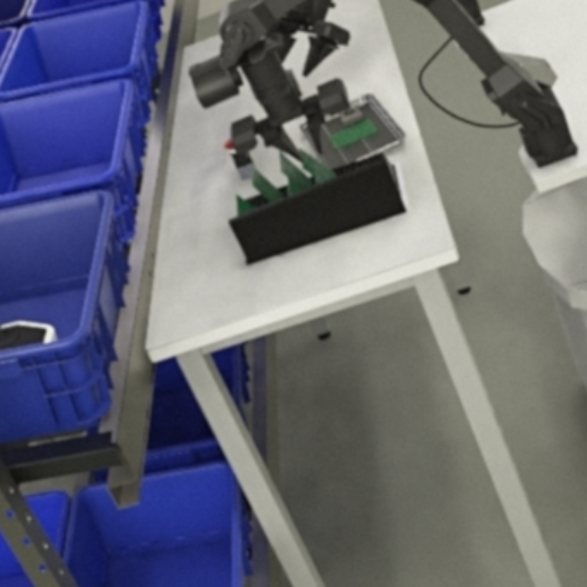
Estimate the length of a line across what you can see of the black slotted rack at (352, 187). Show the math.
True size ≈ 29.2 cm
Edge pixels: (233, 236), (402, 180)
Apparent size = sqrt((402 - 233)^2 + (236 - 180)^2) = 178 px
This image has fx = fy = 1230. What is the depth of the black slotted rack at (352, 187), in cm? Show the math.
Distance from the camera = focal length * true size / apparent size = 1230 * 29.2 / 178 = 201.8 cm
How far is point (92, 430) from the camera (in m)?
2.339
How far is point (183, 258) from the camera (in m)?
2.036
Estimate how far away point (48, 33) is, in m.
2.827
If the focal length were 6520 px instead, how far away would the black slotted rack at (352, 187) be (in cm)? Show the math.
Distance from the camera = focal length * true size / apparent size = 6520 * 29.2 / 178 = 1069.6 cm
